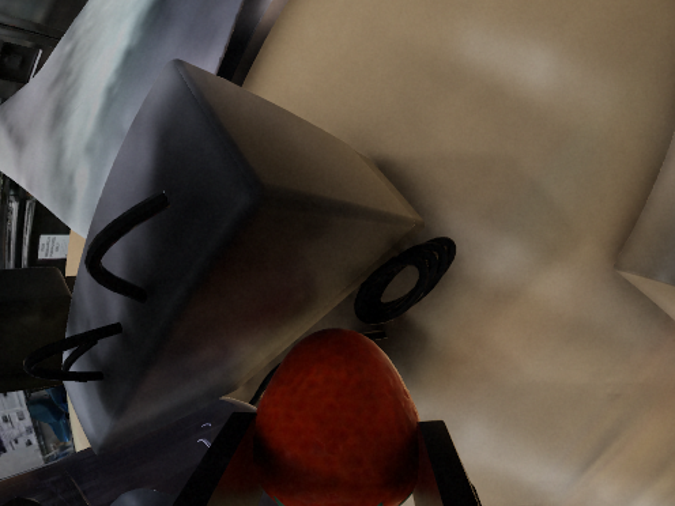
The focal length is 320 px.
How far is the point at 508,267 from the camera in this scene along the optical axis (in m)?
0.084

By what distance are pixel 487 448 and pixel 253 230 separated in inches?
4.10

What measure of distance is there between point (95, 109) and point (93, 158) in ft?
0.073

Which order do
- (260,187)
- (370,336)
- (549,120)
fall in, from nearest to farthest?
(260,187), (549,120), (370,336)

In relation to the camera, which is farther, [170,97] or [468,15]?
[468,15]

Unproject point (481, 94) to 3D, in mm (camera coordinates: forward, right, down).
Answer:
(85, 44, -50)

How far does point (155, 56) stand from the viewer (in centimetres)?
10.8

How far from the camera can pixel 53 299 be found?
0.154 meters

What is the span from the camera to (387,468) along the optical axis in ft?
0.168

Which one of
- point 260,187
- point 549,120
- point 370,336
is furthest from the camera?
point 370,336

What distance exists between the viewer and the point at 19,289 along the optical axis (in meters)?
0.140

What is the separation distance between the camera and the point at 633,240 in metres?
0.061

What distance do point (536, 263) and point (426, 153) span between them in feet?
0.154

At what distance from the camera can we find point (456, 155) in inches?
3.56

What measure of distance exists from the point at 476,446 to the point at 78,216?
0.599ft

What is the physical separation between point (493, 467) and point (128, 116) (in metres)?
0.195

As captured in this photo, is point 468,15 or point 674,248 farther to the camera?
point 468,15

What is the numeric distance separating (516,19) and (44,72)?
0.669ft

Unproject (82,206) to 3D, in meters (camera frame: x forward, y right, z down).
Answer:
(0.111, -0.113, -0.021)

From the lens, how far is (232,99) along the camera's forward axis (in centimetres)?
4.2

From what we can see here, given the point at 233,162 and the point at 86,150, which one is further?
the point at 86,150

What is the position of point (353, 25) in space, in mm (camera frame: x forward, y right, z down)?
(105, 5, -89)

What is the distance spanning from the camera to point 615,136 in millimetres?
66
